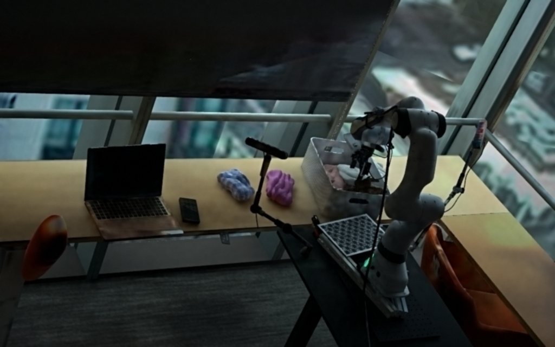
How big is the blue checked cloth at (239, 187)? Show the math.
Physical size ≈ 16.5 cm
Edge pixels: (223, 171), (249, 197)
Apparent size = √((249 − 223)² + (197 − 171)²) = 37 px
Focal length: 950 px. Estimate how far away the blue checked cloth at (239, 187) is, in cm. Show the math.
Depth = focal length × physical size ÷ apparent size = 950 × 16.5 ÷ 37 = 423.6 cm
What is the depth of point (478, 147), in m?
3.97
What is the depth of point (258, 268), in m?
4.92
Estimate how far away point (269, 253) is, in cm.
497.4
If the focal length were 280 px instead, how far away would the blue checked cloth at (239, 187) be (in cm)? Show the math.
Depth = focal length × physical size ÷ apparent size = 280 × 16.5 ÷ 37 = 124.9 cm
